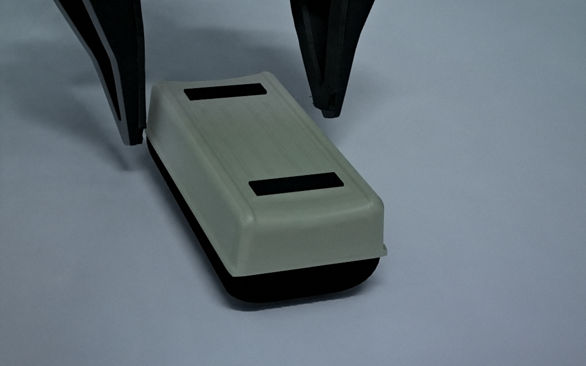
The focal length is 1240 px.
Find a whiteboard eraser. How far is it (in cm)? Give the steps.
Pixel: (205, 135)
Endpoints: (187, 221), (331, 141)
Size in the image = √((331 - 187)² + (221 - 141)²) = 165 px
Actual size ≈ 5.7 cm
Depth = focal length × actual size / size in the image = 1240 × 5.7 / 165 = 42.8 cm
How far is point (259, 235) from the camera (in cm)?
38.9
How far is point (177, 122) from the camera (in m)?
0.444
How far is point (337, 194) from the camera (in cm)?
40.5
